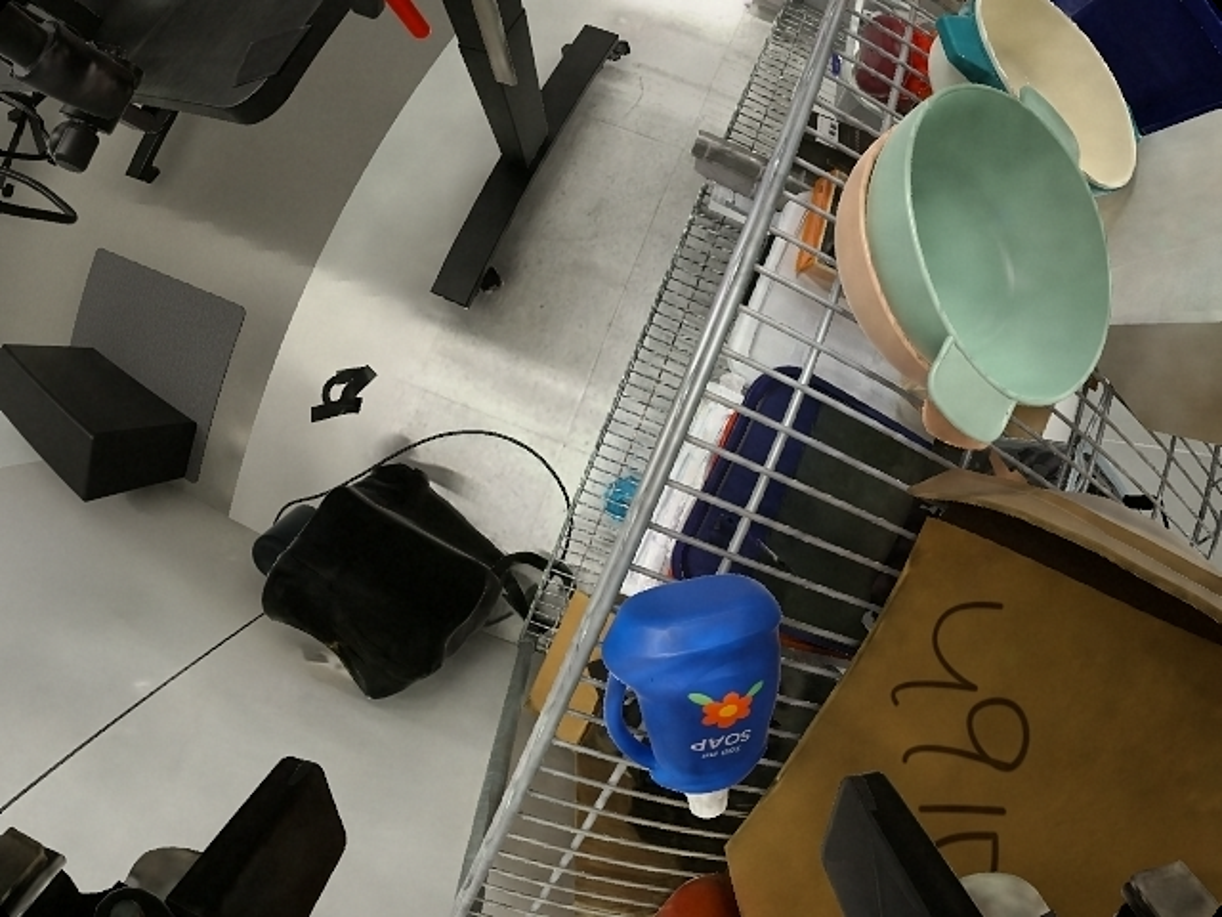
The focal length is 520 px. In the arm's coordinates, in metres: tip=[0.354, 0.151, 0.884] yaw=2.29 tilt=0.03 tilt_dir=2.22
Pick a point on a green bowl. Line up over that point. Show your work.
Green bowl: at (991, 335)
Where the gripper would land: (592, 433)
Gap right in the picture ≈ 0.176 m
Gap up in the picture ≈ 0.100 m
Picture right, in the arm's axes = (cos(yaw), sin(yaw)) = (cos(2.29), sin(2.29)) = (-0.659, 0.752)
Picture up, in the arm's axes = (-sin(yaw), cos(yaw)) = (-0.752, -0.659)
Move = gap right · picture right + gap up · picture up = 0.176 · (-0.659, 0.752) + 0.100 · (-0.752, -0.659) = (-0.191, 0.066) m
Goal = tip + move = (0.354, 0.151) + (-0.191, 0.066) = (0.163, 0.217) m
Length of the move = √((-0.191)² + 0.066²) = 0.202 m
Already lined up (within 0.02 m)? 0.202 ≥ 0.02, so no
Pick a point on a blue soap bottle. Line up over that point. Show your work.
Blue soap bottle: at (699, 700)
Where the gripper would land: (592, 433)
Gap right in the picture ≈ 0.042 m
Gap up in the picture ≈ -0.043 m
Picture right, in the arm's axes = (cos(yaw), sin(yaw)) = (cos(2.29), sin(2.29)) = (-0.659, 0.752)
Picture up, in the arm's axes = (-sin(yaw), cos(yaw)) = (-0.752, -0.659)
Move = gap right · picture right + gap up · picture up = 0.042 · (-0.659, 0.752) + (-0.043) · (-0.752, -0.659) = (0.005, 0.060) m
Goal = tip + move = (0.354, 0.151) + (0.005, 0.060) = (0.359, 0.211) m
Length of the move = √(0.005² + 0.060²) = 0.060 m
Already lined up (within 0.02 m)? 0.060 ≥ 0.02, so no
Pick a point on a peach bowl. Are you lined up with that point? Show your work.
Peach bowl: at (900, 356)
Where the gripper would land: (592, 433)
Gap right in the picture ≈ 0.114 m
Gap up in the picture ≈ 0.085 m
Picture right, in the arm's axes = (cos(yaw), sin(yaw)) = (cos(2.29), sin(2.29)) = (-0.659, 0.752)
Picture up, in the arm's axes = (-sin(yaw), cos(yaw)) = (-0.752, -0.659)
Move = gap right · picture right + gap up · picture up = 0.114 · (-0.659, 0.752) + 0.085 · (-0.752, -0.659) = (-0.139, 0.030) m
Goal = tip + move = (0.354, 0.151) + (-0.139, 0.030) = (0.215, 0.181) m
Length of the move = √((-0.139)² + 0.030²) = 0.142 m
Lined up (within 0.02 m)? 0.142 ≥ 0.02, so no
